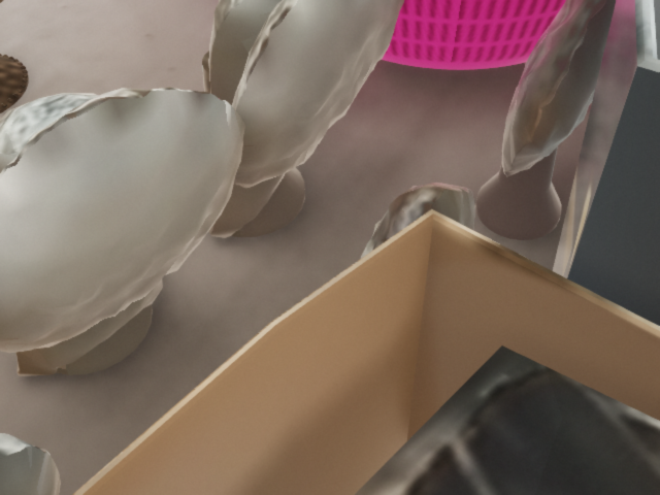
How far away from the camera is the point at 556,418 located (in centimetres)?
19.1

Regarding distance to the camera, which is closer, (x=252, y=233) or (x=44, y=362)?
(x=44, y=362)

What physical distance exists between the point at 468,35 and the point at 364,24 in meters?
0.14

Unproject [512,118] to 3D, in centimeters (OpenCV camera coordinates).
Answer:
(7.0, -5.0, 30.3)

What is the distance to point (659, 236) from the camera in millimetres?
186

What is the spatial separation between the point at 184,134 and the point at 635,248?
13.9 cm

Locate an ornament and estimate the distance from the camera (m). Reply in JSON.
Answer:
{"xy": [111, 213], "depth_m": 0.242}

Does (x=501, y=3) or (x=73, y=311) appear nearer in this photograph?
(x=73, y=311)

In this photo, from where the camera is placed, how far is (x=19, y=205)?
0.22 metres

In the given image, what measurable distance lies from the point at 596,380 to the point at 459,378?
2.08 inches

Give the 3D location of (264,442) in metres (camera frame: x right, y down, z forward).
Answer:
(-0.017, 0.051, 0.207)

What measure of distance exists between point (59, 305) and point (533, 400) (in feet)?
0.49

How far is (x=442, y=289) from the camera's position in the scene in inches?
9.02

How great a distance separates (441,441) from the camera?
191mm

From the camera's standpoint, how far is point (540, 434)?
188mm

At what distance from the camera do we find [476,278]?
21.6 centimetres

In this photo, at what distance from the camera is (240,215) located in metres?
0.37

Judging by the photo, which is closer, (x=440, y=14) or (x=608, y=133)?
(x=608, y=133)
